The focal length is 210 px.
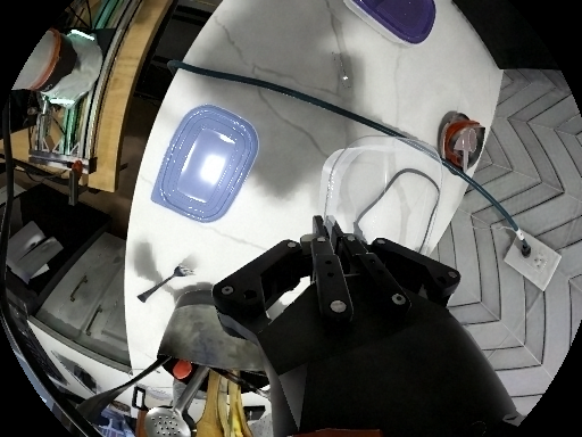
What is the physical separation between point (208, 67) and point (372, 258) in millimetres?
287

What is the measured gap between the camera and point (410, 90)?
282mm

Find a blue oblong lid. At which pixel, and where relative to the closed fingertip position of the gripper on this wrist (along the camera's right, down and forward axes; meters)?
[227,155], offset (-0.110, -0.091, 0.097)

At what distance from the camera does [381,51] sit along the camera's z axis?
0.806 ft

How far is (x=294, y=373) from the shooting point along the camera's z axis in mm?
44

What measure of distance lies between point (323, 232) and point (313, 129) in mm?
197

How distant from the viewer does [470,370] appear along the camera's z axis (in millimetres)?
25

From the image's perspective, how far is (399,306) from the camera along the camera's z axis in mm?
68

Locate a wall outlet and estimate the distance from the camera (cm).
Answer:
[512,255], 25.7 cm

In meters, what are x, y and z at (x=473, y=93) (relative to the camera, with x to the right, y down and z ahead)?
(0.431, -0.294, 0.305)

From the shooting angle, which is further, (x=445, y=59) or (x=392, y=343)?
(x=445, y=59)

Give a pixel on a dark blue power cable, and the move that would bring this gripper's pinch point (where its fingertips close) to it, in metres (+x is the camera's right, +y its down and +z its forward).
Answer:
(200, 71), offset (-0.132, -0.181, 0.022)

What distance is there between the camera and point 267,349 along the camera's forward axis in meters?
0.061

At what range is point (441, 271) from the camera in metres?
0.090

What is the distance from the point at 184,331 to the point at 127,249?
0.556 feet

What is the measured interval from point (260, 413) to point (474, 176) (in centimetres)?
117.3

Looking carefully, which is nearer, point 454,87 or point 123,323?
point 454,87

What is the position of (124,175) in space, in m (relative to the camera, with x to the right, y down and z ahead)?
(-1.008, -0.258, 0.990)

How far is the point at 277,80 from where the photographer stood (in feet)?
0.795

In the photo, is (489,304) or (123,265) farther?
(123,265)

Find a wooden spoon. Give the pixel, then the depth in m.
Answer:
(202, 427), 0.197 m

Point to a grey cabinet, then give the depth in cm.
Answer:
(90, 269), 69.9 cm
